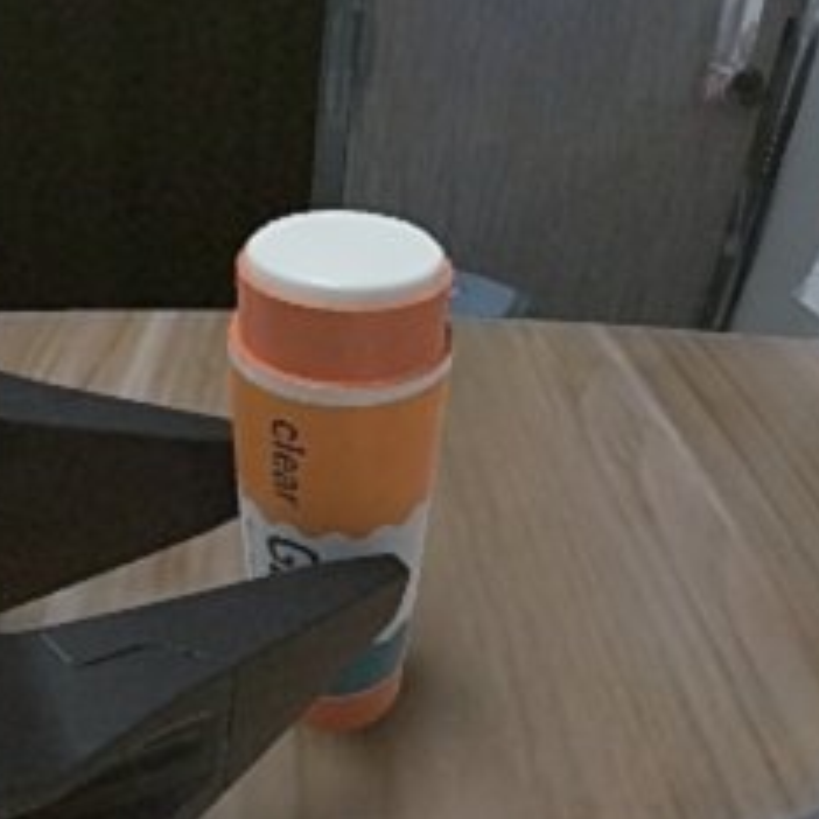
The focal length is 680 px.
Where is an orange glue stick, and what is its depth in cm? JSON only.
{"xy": [348, 432], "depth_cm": 7.6}
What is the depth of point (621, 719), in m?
0.129
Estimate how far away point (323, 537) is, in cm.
8.5
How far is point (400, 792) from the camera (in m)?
0.110
